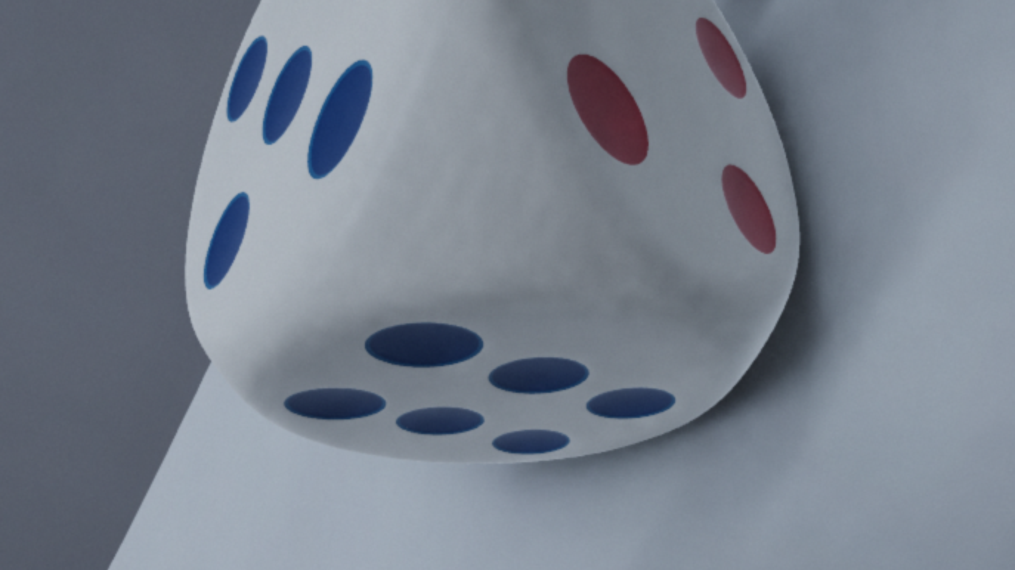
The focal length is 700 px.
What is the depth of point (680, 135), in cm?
10.0
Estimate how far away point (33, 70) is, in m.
0.535
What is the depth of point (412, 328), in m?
0.086
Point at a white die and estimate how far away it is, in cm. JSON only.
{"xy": [594, 157], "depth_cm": 8.0}
